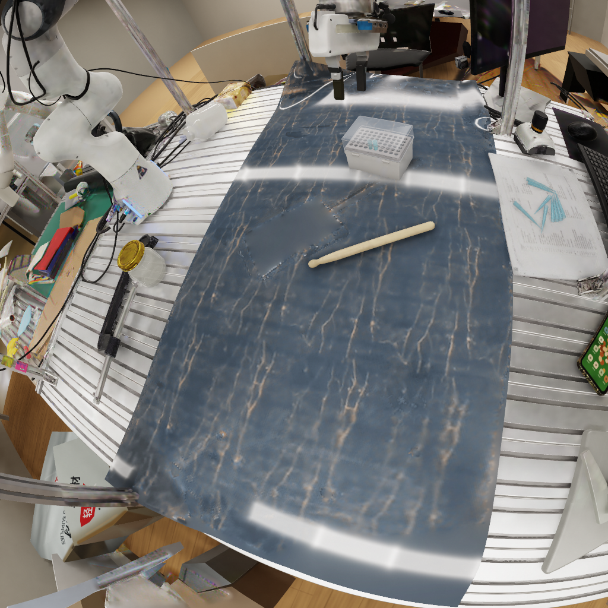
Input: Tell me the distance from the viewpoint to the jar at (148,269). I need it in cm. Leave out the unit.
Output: 54.7
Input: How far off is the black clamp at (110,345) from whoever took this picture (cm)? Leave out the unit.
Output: 50.1
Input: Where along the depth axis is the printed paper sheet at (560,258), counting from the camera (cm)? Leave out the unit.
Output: 37.2
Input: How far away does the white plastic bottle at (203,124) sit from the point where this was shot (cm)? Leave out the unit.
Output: 73.7
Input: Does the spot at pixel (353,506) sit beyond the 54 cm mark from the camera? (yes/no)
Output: no
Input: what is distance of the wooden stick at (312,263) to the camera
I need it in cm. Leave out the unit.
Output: 48.6
